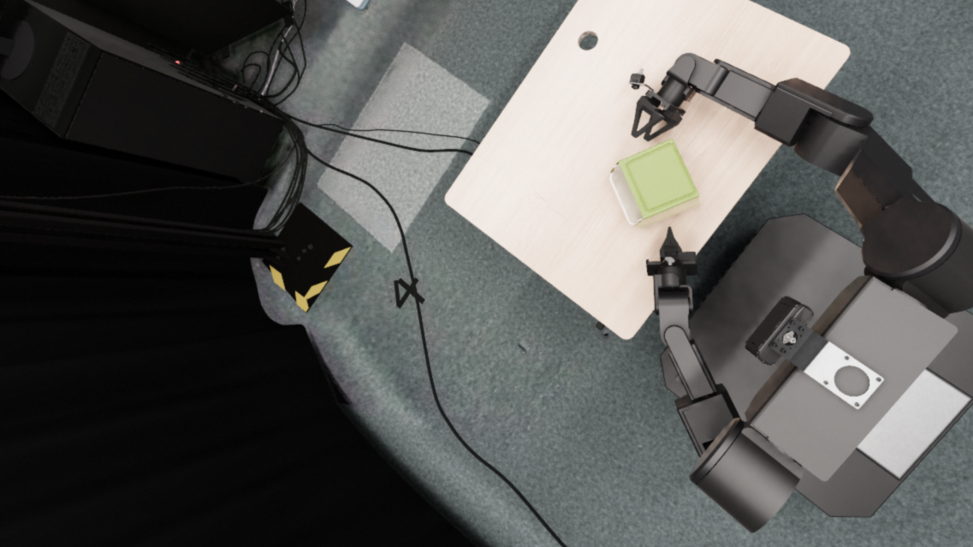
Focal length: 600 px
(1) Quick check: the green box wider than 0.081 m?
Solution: Yes.
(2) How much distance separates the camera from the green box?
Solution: Approx. 1.29 m.
